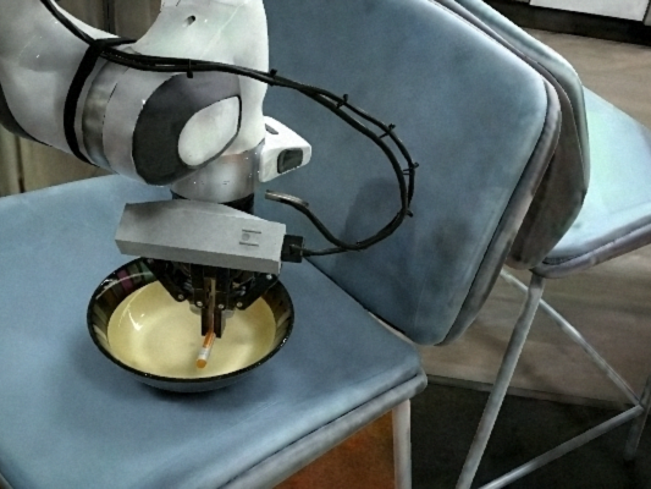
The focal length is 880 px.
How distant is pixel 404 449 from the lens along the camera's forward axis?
3.341 feet

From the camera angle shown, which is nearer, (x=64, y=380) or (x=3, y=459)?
(x=3, y=459)

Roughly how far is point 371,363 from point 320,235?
195 millimetres

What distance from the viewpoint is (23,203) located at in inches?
39.43

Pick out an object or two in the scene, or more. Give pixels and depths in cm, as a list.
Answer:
- pale blue chair [605, 196]: 121.1 cm

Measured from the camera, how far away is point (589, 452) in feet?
5.36

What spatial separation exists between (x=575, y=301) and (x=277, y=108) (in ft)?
3.82

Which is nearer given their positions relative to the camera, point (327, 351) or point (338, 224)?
point (327, 351)

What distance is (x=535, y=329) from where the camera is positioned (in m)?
1.89

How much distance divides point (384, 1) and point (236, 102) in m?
0.33

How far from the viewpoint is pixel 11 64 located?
0.63 metres

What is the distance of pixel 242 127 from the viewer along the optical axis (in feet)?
2.34

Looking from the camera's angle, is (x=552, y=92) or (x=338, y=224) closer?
(x=552, y=92)

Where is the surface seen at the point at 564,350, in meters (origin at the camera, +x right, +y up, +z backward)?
(0.507, -0.224, -1.845)

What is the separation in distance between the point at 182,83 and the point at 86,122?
73 millimetres

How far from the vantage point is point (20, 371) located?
0.86 metres

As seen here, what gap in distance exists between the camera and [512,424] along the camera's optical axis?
1.67m

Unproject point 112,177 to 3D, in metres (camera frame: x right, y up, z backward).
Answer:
(-0.259, 0.081, -1.078)
